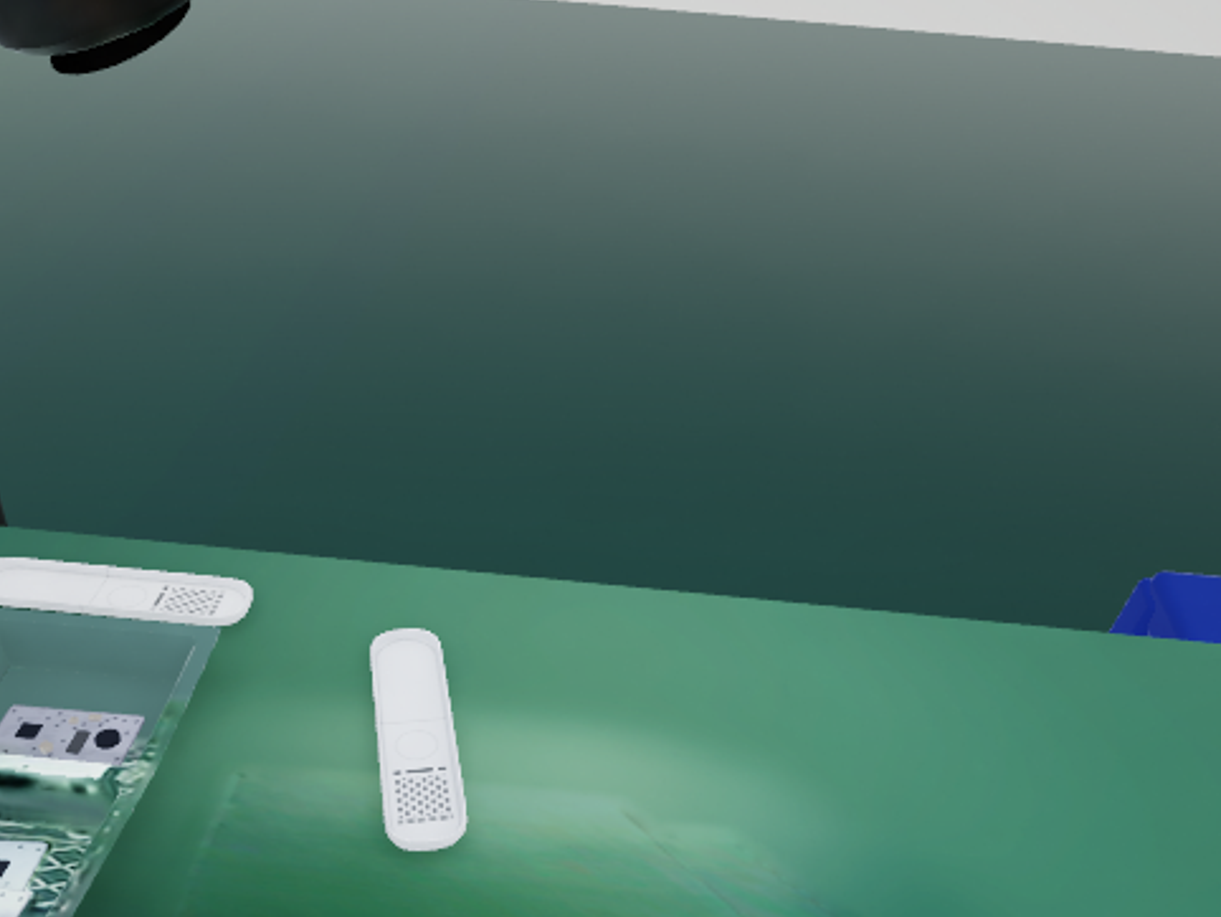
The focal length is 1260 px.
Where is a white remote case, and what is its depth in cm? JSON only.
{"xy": [409, 766], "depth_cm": 60.0}
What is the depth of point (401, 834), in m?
0.56
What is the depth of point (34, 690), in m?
0.62
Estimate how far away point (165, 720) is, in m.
0.58
